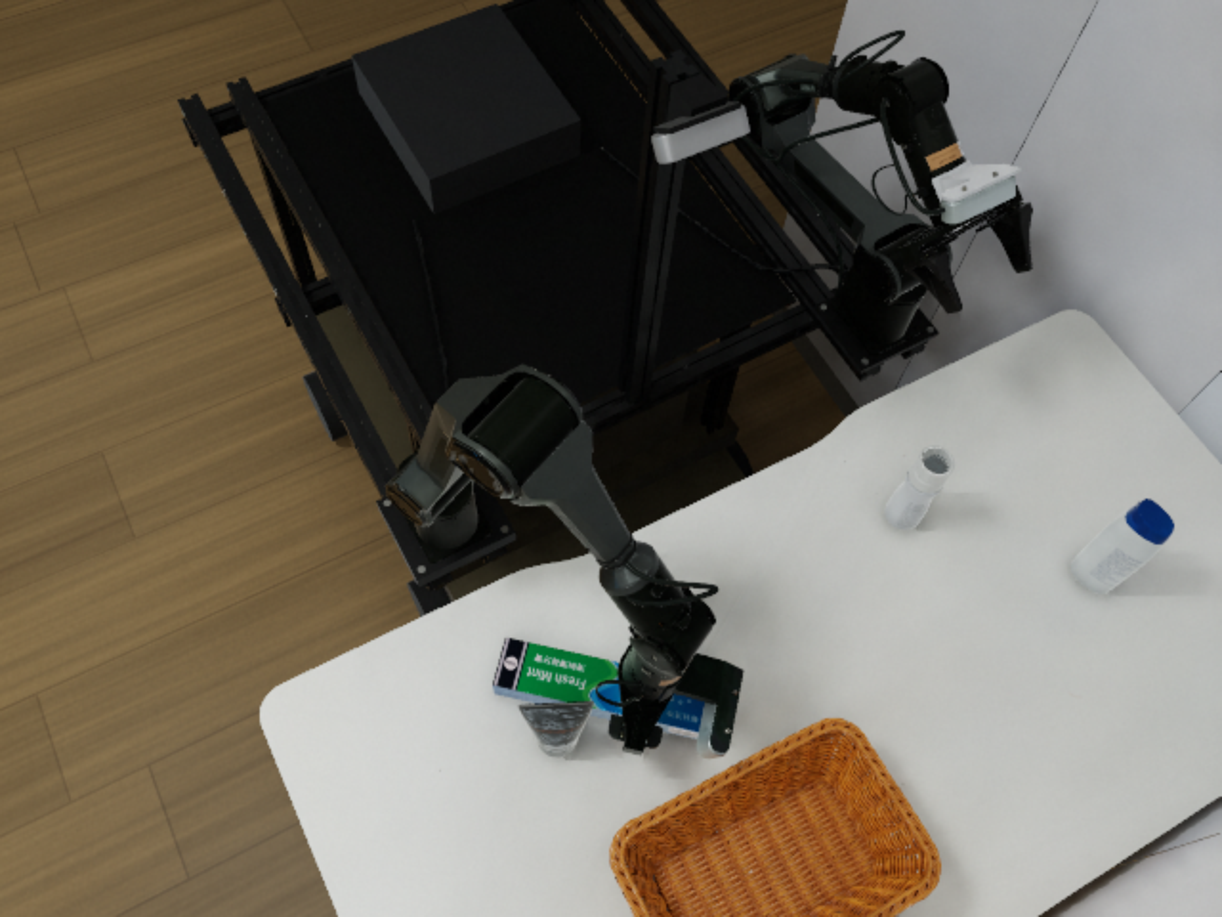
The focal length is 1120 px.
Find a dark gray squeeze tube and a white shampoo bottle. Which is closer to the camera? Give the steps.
Dark gray squeeze tube: at (556, 723), depth ≈ 115.0 cm
White shampoo bottle: at (1106, 572), depth ≈ 130.6 cm
Compare the depths: 115.0 < 130.6
Closer to the camera: dark gray squeeze tube
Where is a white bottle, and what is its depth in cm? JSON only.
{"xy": [905, 507], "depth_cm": 133.2}
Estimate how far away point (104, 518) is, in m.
2.141
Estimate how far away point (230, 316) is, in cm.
237.1
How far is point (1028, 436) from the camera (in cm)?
145.1
